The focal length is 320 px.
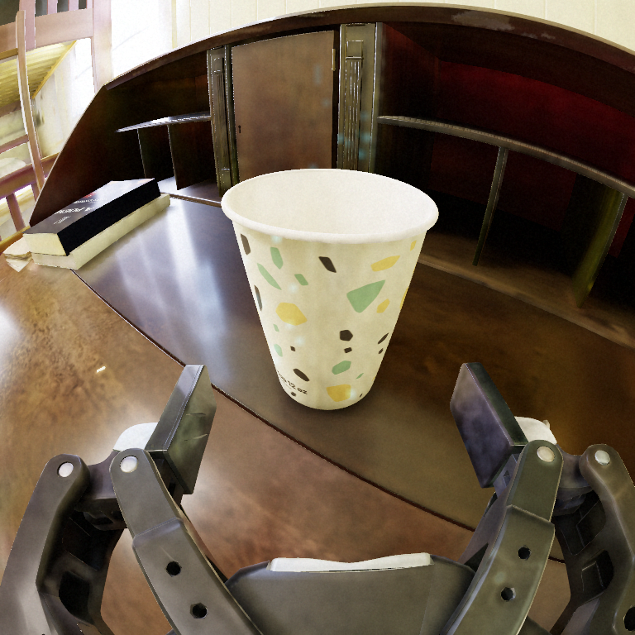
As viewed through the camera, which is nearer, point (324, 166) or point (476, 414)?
point (476, 414)

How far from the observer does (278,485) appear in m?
0.14

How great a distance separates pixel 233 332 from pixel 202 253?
0.14 m

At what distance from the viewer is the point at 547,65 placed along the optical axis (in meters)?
0.20

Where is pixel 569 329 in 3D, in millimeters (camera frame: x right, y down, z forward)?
(229, 11, 227)

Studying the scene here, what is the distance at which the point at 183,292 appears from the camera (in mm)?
263

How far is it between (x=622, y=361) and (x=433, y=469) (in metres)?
0.22

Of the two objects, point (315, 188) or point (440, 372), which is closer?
point (315, 188)

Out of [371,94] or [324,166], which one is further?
[324,166]

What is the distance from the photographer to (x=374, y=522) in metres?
0.13

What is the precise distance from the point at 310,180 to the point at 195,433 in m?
0.13

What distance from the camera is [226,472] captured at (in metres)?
0.15

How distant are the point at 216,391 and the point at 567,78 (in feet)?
1.58

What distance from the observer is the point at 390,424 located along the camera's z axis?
166mm

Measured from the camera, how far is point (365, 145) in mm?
289

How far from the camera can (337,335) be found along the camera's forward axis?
125 millimetres

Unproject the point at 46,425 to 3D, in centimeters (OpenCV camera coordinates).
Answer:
(-19.7, 7.8, 16.3)
